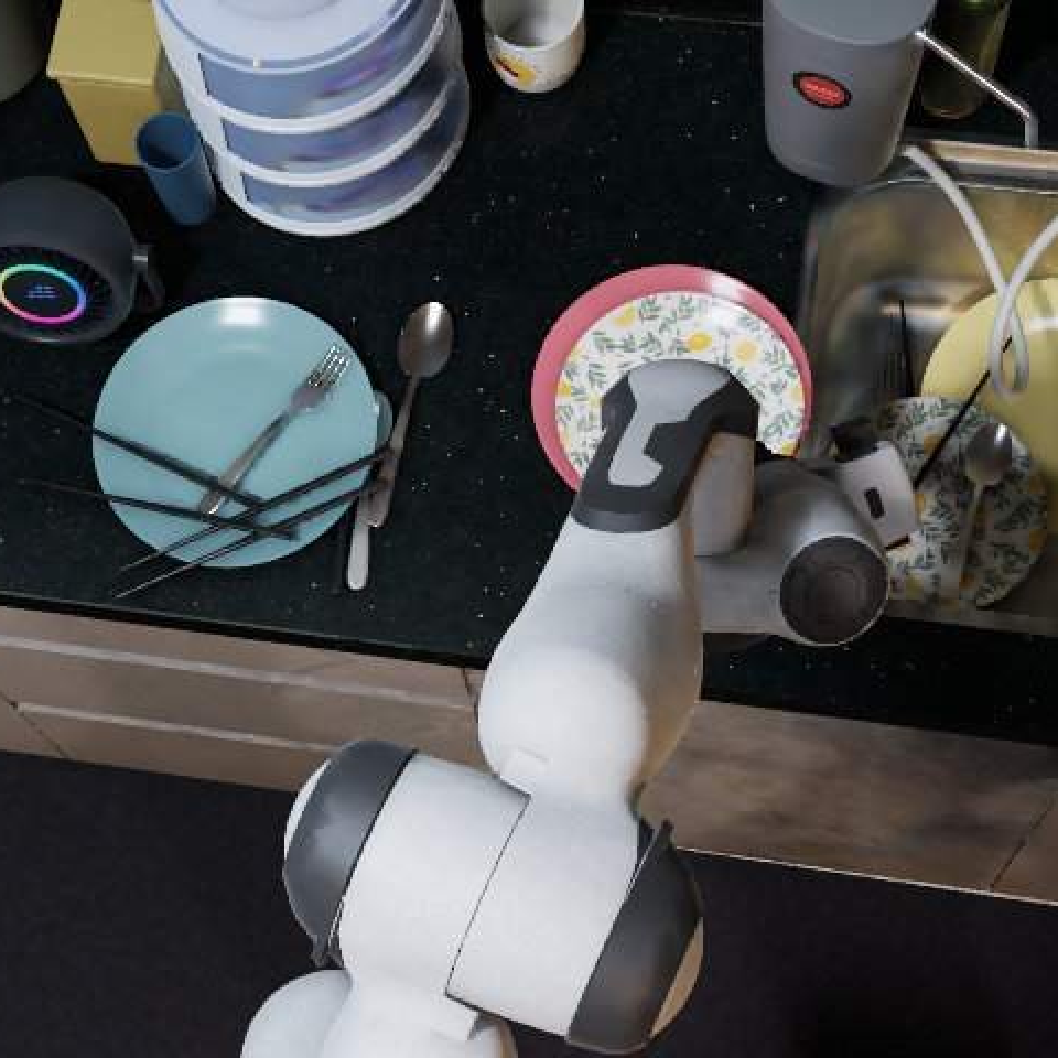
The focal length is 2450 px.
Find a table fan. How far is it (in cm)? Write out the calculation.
Pixel: (3, 258)
Endpoints: (12, 180), (89, 341)
Size in the image = sqrt((89 - 12)^2 + (341 - 180)^2) = 178 px
Real size: about 14.9 cm
Depth = focal length * real size / size in the image = 2450 * 14.9 / 178 = 205.1 cm
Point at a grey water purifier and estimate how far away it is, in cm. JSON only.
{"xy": [862, 93], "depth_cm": 187.7}
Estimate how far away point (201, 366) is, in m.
2.06
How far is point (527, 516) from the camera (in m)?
1.99
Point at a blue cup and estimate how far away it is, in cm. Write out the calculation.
Pixel: (157, 153)
Endpoints: (152, 181), (204, 155)
Size in the image = sqrt((204 - 152)^2 + (181 - 155)^2) = 58 px
Real size: about 4.9 cm
Depth = focal length * real size / size in the image = 2450 * 4.9 / 58 = 207.0 cm
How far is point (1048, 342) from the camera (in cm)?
218.3
